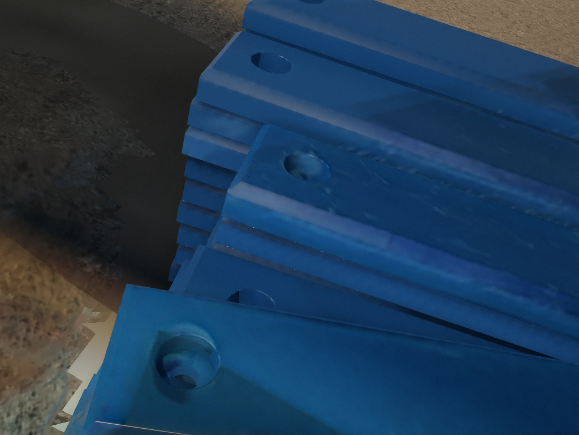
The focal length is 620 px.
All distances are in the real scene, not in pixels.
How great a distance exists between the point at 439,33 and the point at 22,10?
33.62 inches

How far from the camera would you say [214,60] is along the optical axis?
1.865 ft

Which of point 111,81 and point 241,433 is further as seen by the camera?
point 111,81

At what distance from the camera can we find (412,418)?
1.287ft

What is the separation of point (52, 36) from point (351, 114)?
78.9 cm

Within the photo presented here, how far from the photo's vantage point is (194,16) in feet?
4.505

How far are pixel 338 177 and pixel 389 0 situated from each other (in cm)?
177.9

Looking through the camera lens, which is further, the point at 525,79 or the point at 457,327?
the point at 525,79

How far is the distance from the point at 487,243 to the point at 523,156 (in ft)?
0.404

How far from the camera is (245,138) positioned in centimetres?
57.8

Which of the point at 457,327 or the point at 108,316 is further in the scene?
the point at 108,316

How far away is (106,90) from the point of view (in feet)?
3.430

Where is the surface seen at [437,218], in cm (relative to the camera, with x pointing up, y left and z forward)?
(-0.1, -11.8, 49.5)

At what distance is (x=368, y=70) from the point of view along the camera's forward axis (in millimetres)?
656

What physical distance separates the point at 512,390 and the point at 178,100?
0.847m

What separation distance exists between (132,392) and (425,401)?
0.606 ft

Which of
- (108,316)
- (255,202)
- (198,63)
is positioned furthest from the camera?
(198,63)

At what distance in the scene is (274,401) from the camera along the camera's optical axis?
14.89 inches

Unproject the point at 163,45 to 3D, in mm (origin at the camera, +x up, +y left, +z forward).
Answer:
(337, 248, 1227)

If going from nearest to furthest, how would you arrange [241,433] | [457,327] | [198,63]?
[241,433] < [457,327] < [198,63]

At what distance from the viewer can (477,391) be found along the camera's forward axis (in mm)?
419

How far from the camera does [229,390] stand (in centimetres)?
37.7

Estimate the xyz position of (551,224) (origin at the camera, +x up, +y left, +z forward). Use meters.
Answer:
(-0.006, -0.224, 0.533)
